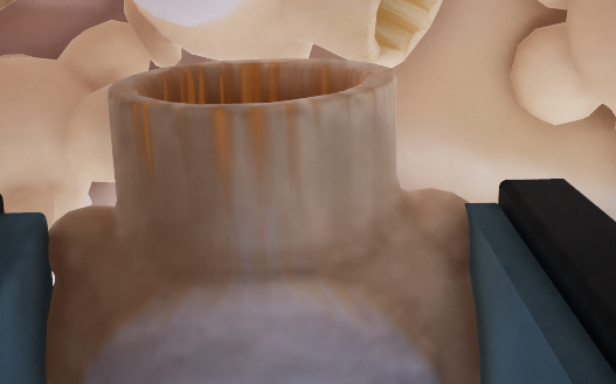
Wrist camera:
- range to pixel (x=304, y=145): 6 centimetres
- pixel (x=438, y=36) camera depth: 12 centimetres
- pixel (x=2, y=220) z distance from camera: 6 centimetres
